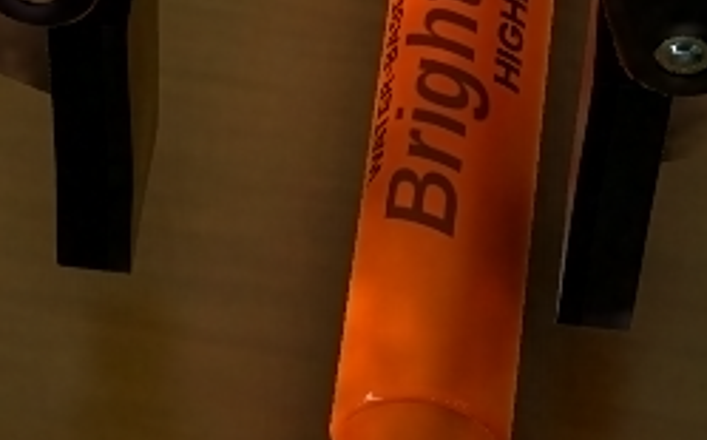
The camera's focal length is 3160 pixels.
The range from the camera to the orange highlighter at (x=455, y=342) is 30.9 cm.
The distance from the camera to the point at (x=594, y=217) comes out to 30.2 cm.
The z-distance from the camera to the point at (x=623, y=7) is 27.7 cm.
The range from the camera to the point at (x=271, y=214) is 34.2 cm.
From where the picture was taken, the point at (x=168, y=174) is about 34.6 cm away.
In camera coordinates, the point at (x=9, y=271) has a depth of 33.7 cm.
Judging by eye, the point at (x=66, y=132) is 30.2 cm from the camera.
